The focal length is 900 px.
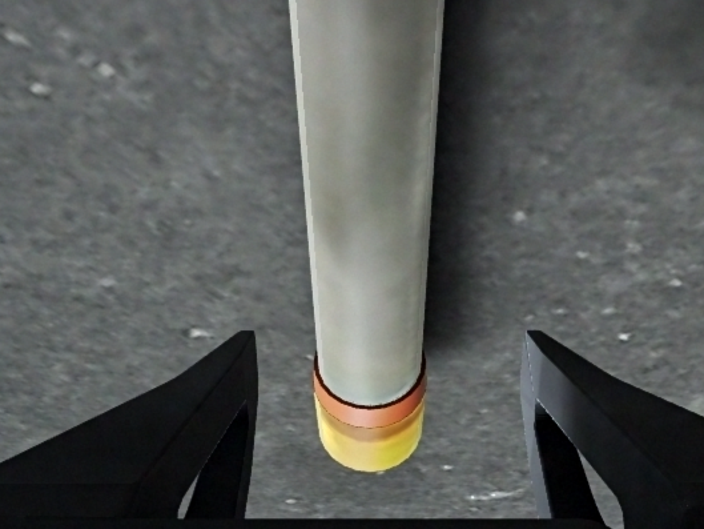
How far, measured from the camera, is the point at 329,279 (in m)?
0.19

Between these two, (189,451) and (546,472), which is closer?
(189,451)

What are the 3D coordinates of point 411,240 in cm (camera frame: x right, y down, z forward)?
(1.2, -0.5, 17.8)

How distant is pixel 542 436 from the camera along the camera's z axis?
15.9cm

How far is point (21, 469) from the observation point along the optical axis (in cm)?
10.1

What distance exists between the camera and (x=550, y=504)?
152 millimetres

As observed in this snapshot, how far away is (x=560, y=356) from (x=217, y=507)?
0.204 ft

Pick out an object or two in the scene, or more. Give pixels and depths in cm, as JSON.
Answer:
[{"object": "grey tube", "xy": [362, 96], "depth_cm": 14.7}]

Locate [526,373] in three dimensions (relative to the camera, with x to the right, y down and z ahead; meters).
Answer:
(0.033, 0.020, 0.169)

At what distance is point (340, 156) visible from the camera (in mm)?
159

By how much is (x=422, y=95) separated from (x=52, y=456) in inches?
3.27

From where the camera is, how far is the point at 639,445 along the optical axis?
0.11 meters

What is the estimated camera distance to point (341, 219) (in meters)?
0.17

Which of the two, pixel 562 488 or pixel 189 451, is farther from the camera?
pixel 562 488

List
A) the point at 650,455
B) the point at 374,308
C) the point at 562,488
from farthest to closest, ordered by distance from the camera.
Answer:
the point at 374,308 → the point at 562,488 → the point at 650,455

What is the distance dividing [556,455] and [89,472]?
8.6 cm

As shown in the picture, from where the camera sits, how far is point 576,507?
15.1 cm

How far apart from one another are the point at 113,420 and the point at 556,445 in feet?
0.26
